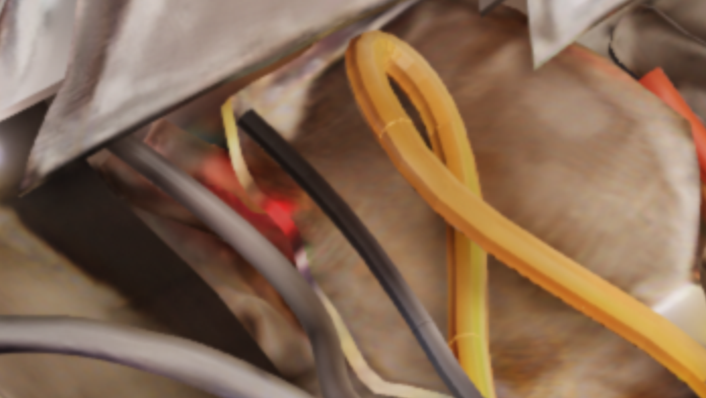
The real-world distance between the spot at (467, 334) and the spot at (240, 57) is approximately 8.3 centimeters.
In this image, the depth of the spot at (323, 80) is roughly 85.1 centimeters.
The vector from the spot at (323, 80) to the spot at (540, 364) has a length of 10.9 centimeters.
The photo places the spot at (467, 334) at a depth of 76.7 centimeters.
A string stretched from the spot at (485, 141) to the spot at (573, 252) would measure 3.8 centimeters.
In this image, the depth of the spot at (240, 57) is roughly 80.1 centimeters.
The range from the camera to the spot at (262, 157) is 84.6 centimeters.
